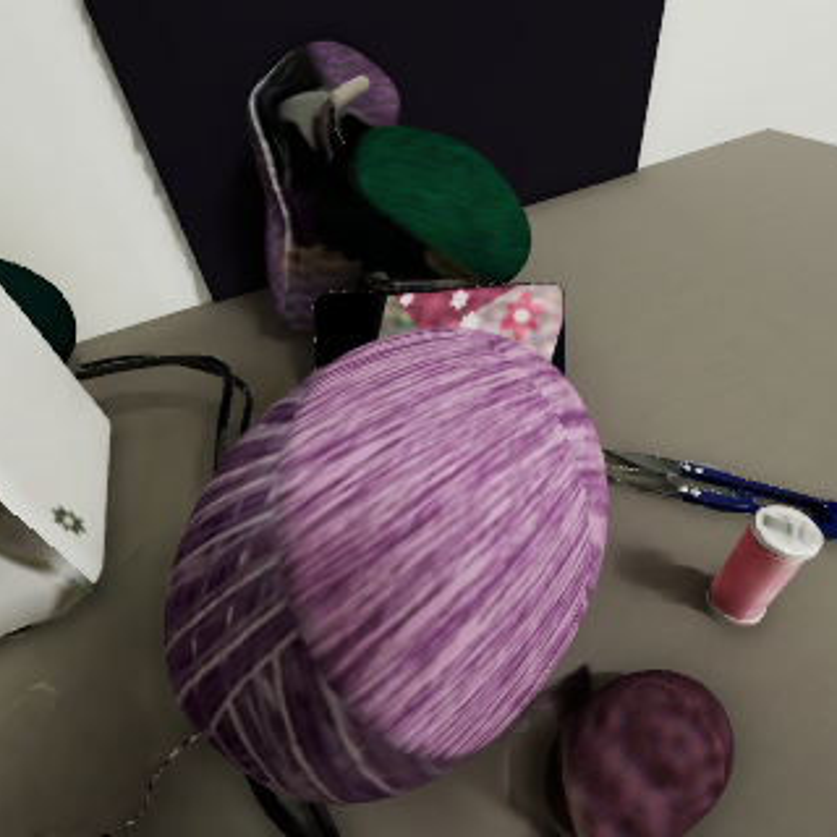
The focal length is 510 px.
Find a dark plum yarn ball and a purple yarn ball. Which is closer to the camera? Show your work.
Dark plum yarn ball: pixel (631, 762), depth ≈ 15.8 cm
Purple yarn ball: pixel (472, 547), depth ≈ 13.5 cm
Comparison: 13.5 < 15.8
Closer to the camera: purple yarn ball
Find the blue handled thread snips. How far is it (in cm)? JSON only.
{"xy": [655, 477], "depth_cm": 26.5}
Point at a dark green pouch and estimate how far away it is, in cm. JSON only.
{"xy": [451, 215], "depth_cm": 30.9}
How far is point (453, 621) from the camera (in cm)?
13.0
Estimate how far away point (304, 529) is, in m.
0.136
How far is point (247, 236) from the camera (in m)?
0.425
